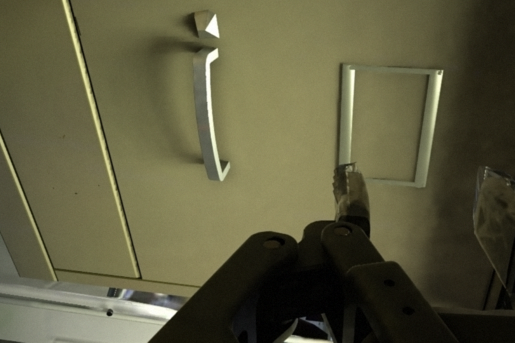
<question>If I want the fingers aimed exactly at the spot at [97, 249], how do I shift them without going forward?</question>
<answer>Left by 243 mm, down by 144 mm</answer>
<question>Please report the distance between the fingertips and the spot at [30, 203].</question>
<answer>355 mm</answer>
<question>How far must the end effector move forward until its tips are level with the spot at [97, 249]?</question>
<answer>181 mm</answer>
